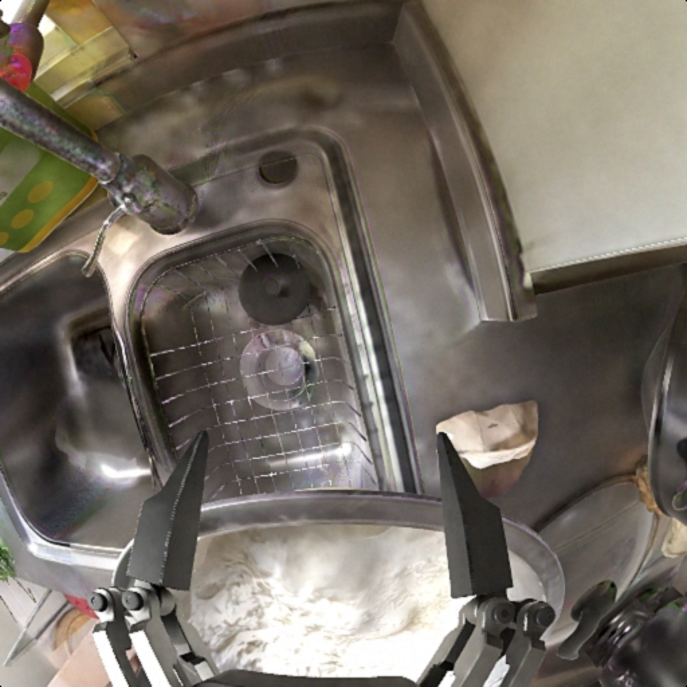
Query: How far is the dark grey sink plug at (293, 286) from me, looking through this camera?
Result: 33 centimeters
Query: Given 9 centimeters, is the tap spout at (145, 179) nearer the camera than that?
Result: no
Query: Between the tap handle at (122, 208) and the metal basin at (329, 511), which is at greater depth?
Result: the tap handle
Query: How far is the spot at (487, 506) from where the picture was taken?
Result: 9 centimeters
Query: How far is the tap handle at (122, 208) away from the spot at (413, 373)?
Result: 26 centimeters
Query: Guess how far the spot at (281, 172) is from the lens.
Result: 26 centimeters
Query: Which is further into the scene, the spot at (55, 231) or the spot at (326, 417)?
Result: the spot at (326, 417)
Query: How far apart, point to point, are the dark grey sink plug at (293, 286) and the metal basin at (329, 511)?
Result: 23 centimeters
